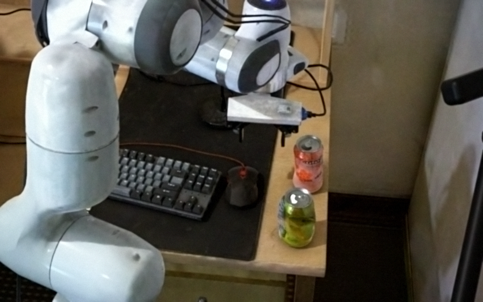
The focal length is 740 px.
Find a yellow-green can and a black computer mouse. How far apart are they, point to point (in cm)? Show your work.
Yellow-green can: pixel (298, 213), depth: about 140.6 cm
Black computer mouse: pixel (241, 188), depth: about 154.4 cm
Offset across the image: about 11.6 cm
Depth offset = 154.4 - 140.6 = 13.8 cm
Straight-line distance = sqrt(offset across the image^2 + depth offset^2) = sqrt(11.6^2 + 13.8^2) = 18.0 cm
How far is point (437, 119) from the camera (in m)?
2.130
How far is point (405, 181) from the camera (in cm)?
242.6
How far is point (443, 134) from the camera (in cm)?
203.7
